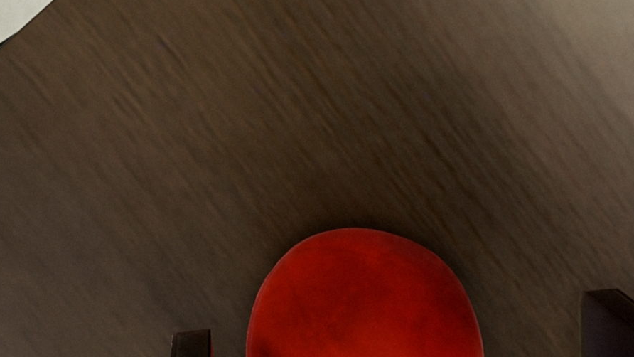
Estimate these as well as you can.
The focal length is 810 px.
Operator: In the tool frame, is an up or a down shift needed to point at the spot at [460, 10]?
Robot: In the gripper frame, the vertical direction toward the spot at [460, 10] is up.
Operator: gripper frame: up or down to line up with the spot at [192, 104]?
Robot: To aim directly at the spot at [192, 104], the end effector must shift, in its own frame, up.
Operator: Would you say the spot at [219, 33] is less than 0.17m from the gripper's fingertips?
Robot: yes
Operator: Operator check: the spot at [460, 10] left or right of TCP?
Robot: I'd say right.
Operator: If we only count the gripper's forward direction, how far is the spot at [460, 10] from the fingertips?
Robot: Approx. 2.5cm.
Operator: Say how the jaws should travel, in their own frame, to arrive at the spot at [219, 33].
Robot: The fingertips will meet the spot at [219, 33] after a gripper-frame move of 3.4cm to the left, 6.1cm up and 3.0cm forward.
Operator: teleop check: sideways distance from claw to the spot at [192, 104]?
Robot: Roughly 4.0cm to the left for the spot at [192, 104].
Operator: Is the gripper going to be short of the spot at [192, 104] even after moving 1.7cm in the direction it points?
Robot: yes
